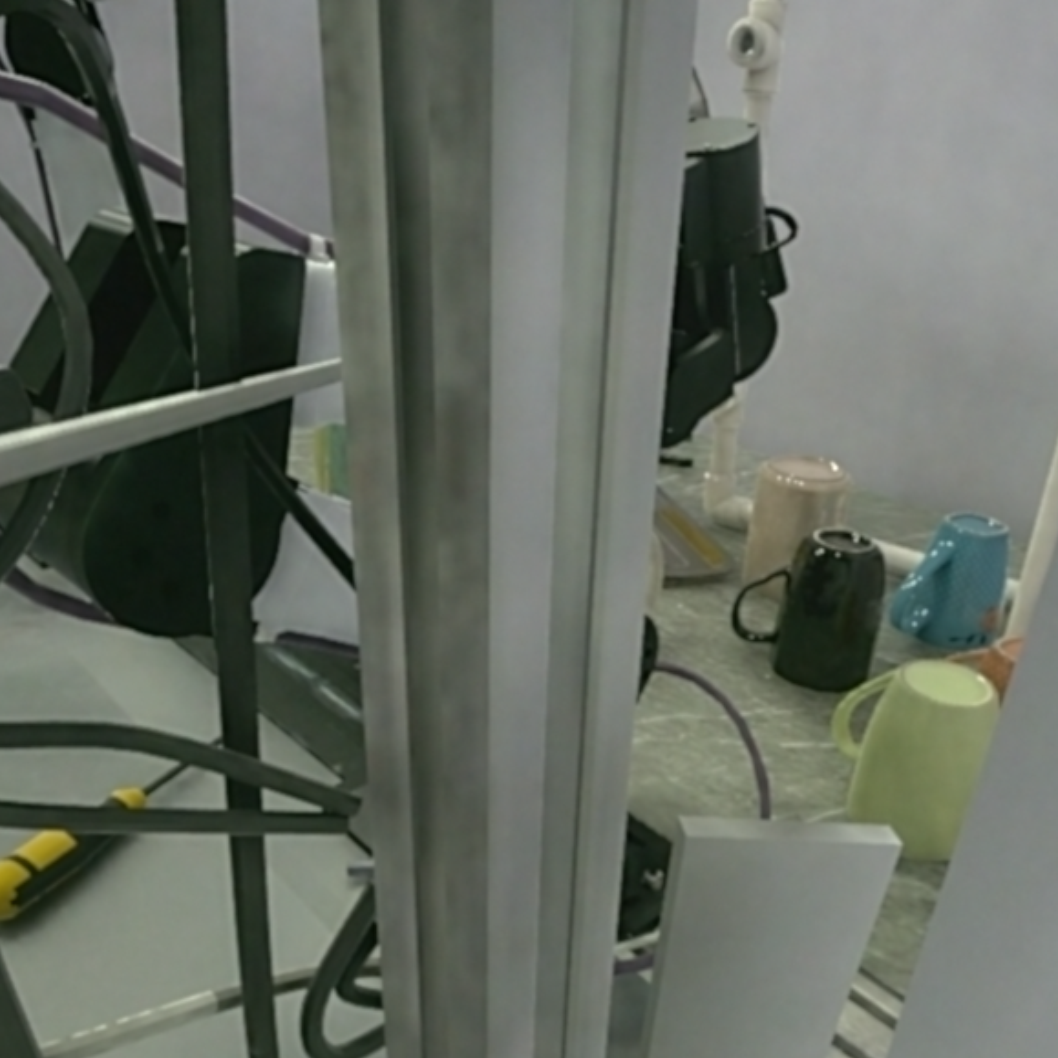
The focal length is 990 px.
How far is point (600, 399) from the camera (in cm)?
12.2
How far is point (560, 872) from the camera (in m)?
0.164
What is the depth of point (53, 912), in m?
0.503
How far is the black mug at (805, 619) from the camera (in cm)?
77.1
